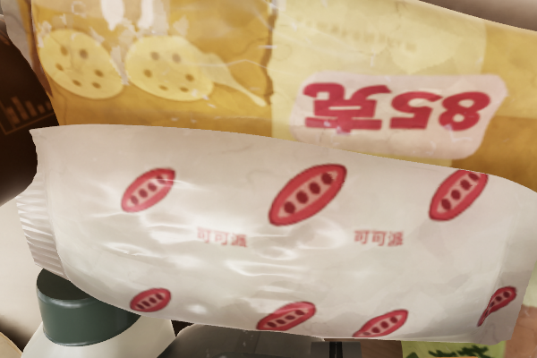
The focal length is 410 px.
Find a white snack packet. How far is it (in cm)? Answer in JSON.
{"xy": [102, 200], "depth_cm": 11.1}
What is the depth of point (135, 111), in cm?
12.3
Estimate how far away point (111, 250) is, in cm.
11.5
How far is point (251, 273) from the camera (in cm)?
11.1
